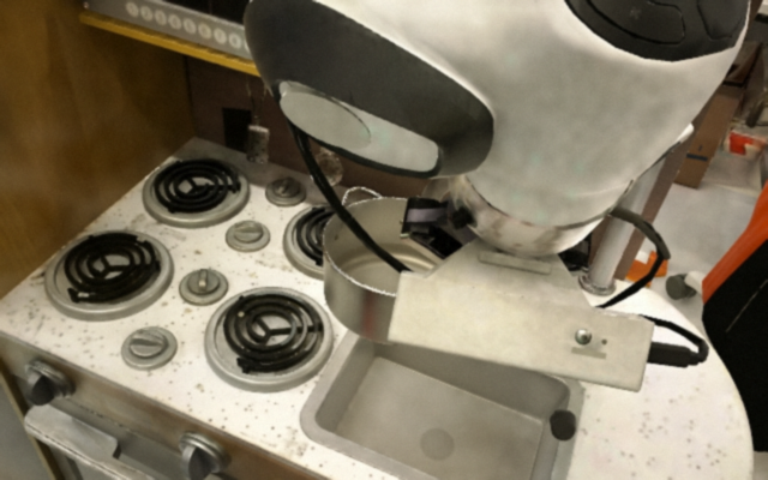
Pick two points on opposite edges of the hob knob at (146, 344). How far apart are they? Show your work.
Physical span ≈ 3.6 cm
Endpoints: (129, 344), (165, 344)
Apparent span = 165 − 129 = 36 px
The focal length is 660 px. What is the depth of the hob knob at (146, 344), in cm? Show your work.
Depth = focal length × physical span ÷ apparent span = 660 × 3.6 ÷ 36 = 66.0 cm
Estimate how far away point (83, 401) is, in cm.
71.7
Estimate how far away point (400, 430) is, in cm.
70.8
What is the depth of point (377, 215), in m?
0.57
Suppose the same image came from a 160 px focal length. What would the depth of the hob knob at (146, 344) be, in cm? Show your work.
Depth = focal length × physical span ÷ apparent span = 160 × 3.6 ÷ 36 = 16.0 cm
